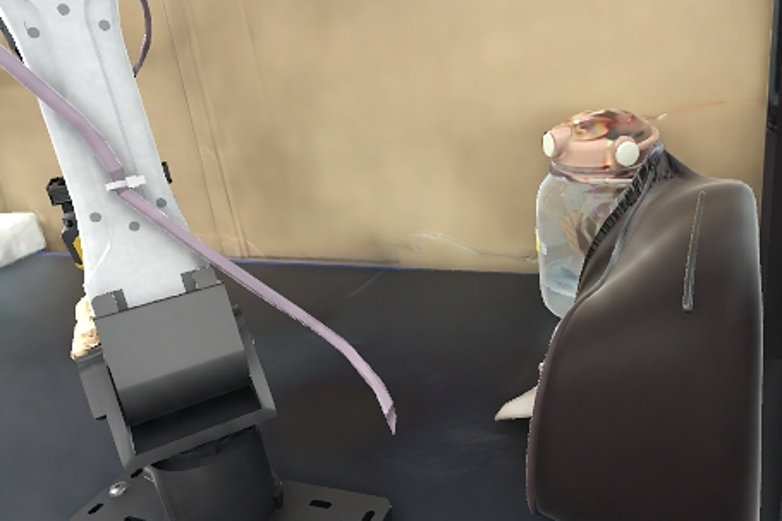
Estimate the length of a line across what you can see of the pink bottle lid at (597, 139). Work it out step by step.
Actual size: about 9.5 cm
Endpoints: (541, 139), (656, 139)
Size in the image = 656 - 541 = 115 px
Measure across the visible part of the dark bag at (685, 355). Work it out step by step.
Actual size: about 10.2 cm
Endpoints: (552, 336), (763, 366)
Size in the image = sqrt((763 - 552)^2 + (366 - 336)^2) = 213 px
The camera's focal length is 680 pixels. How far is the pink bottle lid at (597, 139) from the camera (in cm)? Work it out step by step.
Distance = focal length * actual size / size in the image = 680 * 9.5 / 115 = 56.2 cm
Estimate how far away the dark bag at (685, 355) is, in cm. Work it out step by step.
Distance = focal length * actual size / size in the image = 680 * 10.2 / 213 = 32.6 cm
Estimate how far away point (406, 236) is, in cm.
78.0
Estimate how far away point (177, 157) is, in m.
0.866
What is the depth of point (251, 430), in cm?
39.1
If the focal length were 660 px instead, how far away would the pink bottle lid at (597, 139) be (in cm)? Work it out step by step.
Distance = focal length * actual size / size in the image = 660 * 9.5 / 115 = 54.5 cm
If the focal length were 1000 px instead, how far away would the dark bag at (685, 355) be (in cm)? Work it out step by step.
Distance = focal length * actual size / size in the image = 1000 * 10.2 / 213 = 47.9 cm
